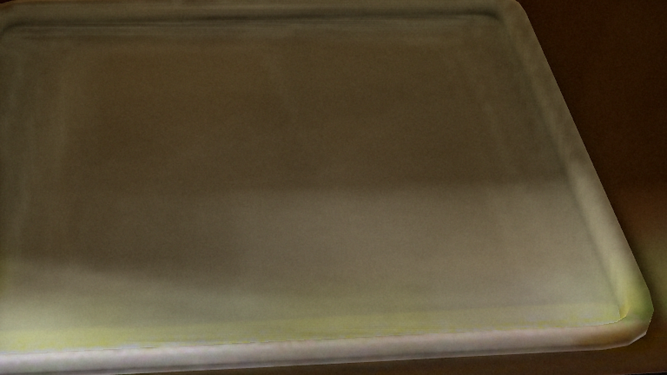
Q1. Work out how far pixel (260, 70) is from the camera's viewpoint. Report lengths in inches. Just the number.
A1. 10.1

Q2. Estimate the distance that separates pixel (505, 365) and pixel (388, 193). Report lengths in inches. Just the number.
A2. 1.8

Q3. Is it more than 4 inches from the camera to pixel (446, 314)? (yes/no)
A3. Yes.

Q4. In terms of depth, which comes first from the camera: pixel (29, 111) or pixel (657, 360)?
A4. pixel (657, 360)

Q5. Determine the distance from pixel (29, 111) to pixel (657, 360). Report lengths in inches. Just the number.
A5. 5.7

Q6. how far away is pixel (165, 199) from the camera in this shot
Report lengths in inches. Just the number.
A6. 8.6

